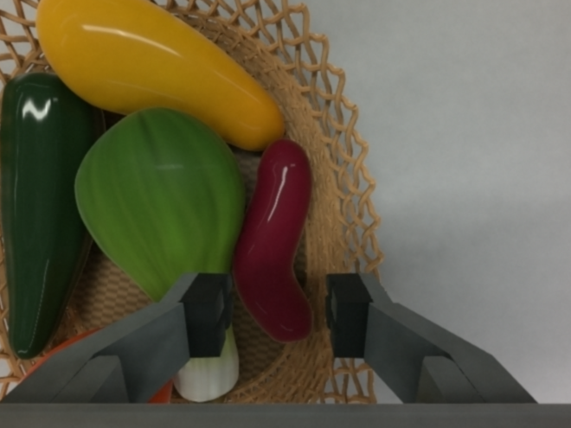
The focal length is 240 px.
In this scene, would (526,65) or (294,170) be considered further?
(526,65)

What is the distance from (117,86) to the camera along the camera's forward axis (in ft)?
0.38

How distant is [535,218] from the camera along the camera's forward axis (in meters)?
0.17

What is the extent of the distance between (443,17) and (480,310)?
20.9 centimetres

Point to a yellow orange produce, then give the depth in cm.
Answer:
(153, 61), 11.3 cm

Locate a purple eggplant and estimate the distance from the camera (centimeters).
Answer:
[270,255], 13.2 centimeters

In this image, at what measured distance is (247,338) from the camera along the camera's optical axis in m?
0.17

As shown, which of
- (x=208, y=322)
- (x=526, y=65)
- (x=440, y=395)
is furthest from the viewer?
(x=526, y=65)

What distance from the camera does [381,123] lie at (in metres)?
0.17

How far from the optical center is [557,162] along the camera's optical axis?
0.540 feet

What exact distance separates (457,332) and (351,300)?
0.550ft

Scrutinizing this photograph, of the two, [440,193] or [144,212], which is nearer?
[144,212]

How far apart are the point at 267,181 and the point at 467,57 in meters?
0.17

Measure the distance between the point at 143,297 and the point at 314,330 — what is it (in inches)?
4.83

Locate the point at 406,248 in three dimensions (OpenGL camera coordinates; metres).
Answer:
(0.087, -0.024, -0.171)

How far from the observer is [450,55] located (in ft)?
0.53

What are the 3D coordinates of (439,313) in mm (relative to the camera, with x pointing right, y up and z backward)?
(111, -71, -175)

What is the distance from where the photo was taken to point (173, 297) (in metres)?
0.06

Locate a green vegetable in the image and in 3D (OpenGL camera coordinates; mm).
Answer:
[184,177], at (-45, 17, -106)

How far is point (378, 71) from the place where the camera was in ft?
0.53
